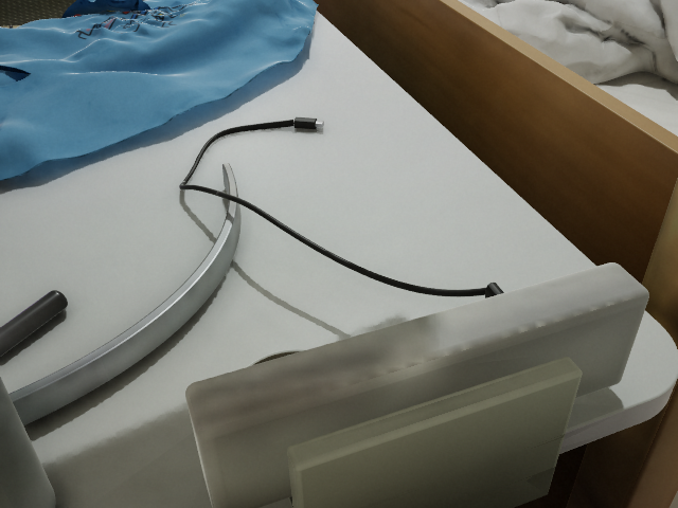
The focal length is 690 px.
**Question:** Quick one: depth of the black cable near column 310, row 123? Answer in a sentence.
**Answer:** It's 0.609 m away.

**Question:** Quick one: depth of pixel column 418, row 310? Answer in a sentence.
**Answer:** It's 0.428 m away.

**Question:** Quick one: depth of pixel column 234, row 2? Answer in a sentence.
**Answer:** It's 0.757 m away.

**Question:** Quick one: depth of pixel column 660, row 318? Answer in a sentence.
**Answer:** It's 0.490 m away.

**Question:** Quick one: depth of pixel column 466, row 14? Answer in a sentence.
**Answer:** It's 0.685 m away.

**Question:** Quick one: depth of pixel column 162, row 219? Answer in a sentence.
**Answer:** It's 0.509 m away.

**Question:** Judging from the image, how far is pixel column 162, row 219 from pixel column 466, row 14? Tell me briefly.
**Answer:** Somewhere around 0.376 m.

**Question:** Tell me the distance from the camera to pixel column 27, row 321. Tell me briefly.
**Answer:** Somewhere near 0.407 m.

